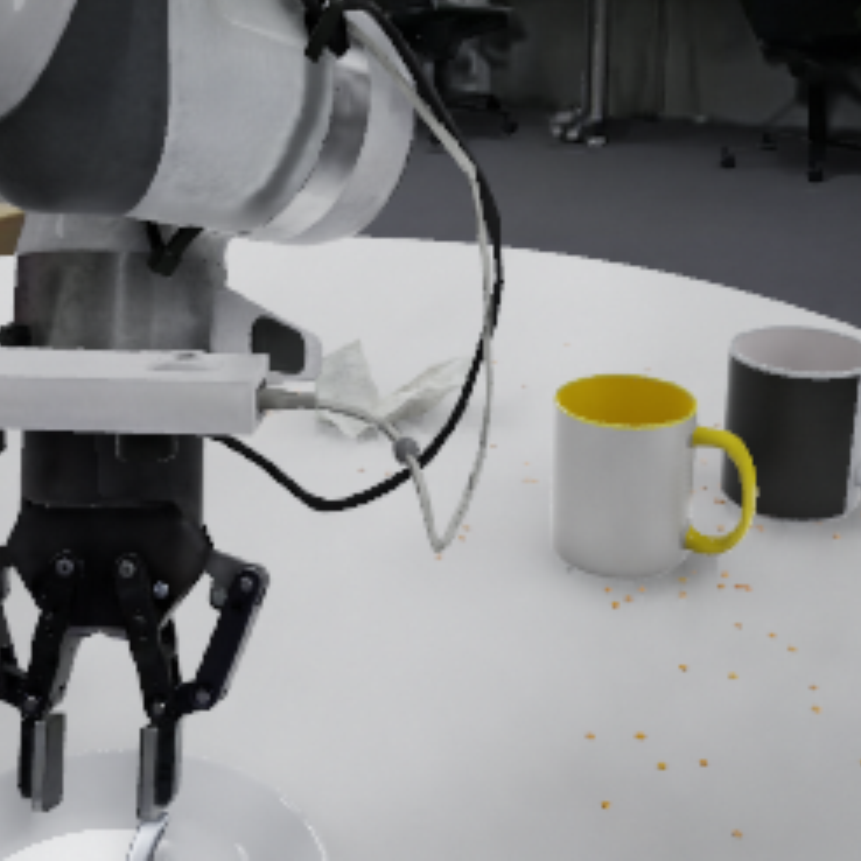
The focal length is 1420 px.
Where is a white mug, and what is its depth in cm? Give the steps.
Position in the image: (610, 428)
Edge pixels: (553, 477), (756, 477)
Size in pixels = 756 - 553 = 203 px
Physical size ≈ 11.2 cm
Depth = focal length * physical size / size in pixels = 1420 * 11.2 / 203 = 78.3 cm
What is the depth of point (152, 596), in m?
0.575
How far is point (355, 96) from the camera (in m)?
0.506
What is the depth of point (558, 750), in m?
0.669
